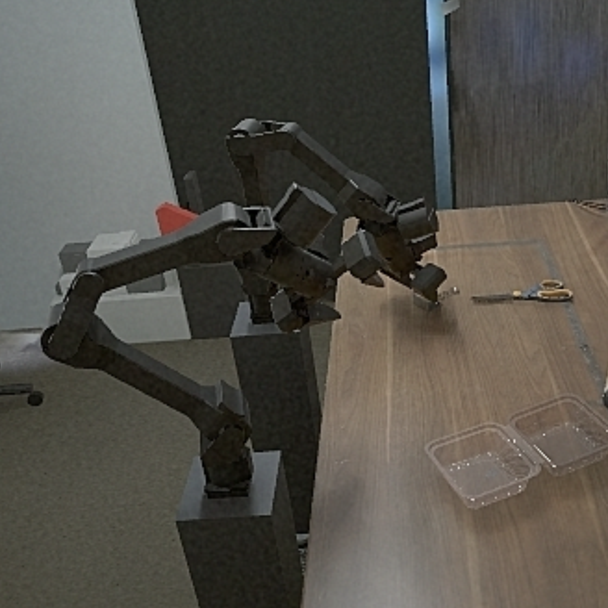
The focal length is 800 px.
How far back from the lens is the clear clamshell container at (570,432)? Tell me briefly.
1.22 m.
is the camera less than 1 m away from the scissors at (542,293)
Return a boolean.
false
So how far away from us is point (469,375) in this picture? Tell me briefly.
Maybe 1.39 m.
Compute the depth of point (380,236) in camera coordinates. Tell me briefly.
1.46 m or so.
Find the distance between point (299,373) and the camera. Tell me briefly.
Depth: 1.65 m.
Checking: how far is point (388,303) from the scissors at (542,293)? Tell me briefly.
About 0.31 m, straight-line.
